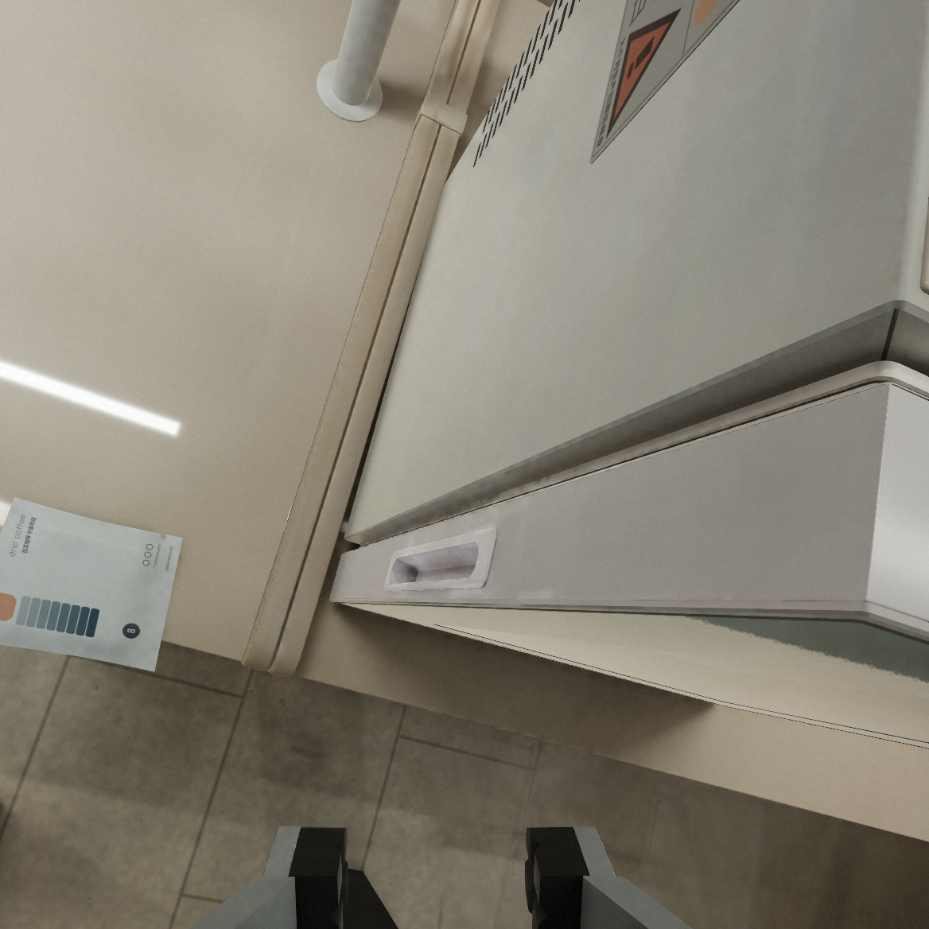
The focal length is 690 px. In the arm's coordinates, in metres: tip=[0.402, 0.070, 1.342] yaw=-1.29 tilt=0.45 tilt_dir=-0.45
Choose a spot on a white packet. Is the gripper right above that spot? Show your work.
White packet: pixel (75, 595)
Going straight down, the gripper lands at: (223, 630)
Gap right in the image ≈ -0.132 m
Gap up in the image ≈ 0.059 m
Image right, in the arm's axes = (cos(yaw), sin(yaw)) = (cos(-1.29), sin(-1.29)) = (0.277, -0.961)
Image up, in the arm's axes = (-sin(yaw), cos(yaw)) = (0.961, 0.277)
Move = gap right * image right + gap up * image up = -0.132 * (0.277, -0.961) + 0.059 * (0.961, 0.277) = (0.020, 0.143) m
New position = tip + move = (0.402, 0.070) + (0.020, 0.143) = (0.422, 0.213) m
Distance to move = sqrt(0.020^2 + 0.143^2) = 0.144 m
Lined up (within 0.02 m)? 0.144 >= 0.02, so no
